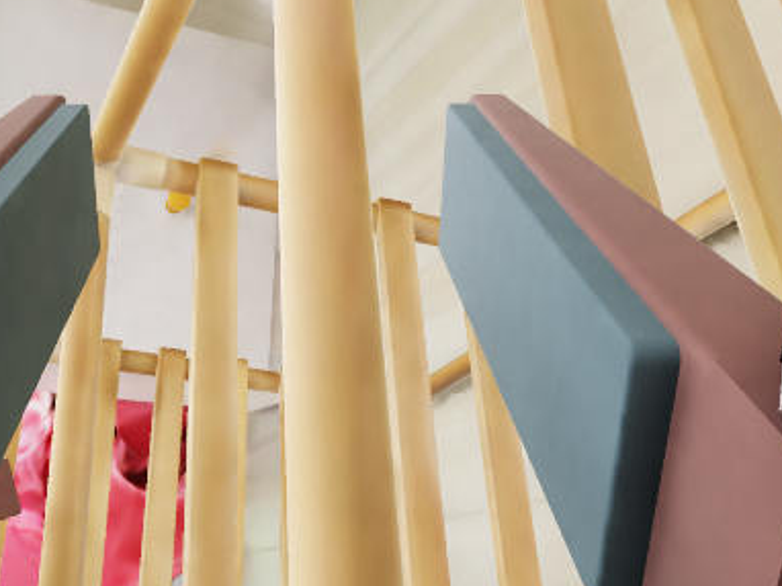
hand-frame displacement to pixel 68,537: left 8.4 cm, then down 21.0 cm, then forward 17.8 cm
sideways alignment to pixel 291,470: right 0.3 cm
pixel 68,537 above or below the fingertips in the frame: below
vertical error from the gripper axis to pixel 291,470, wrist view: down 5.3 cm
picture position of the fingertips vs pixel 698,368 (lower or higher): higher
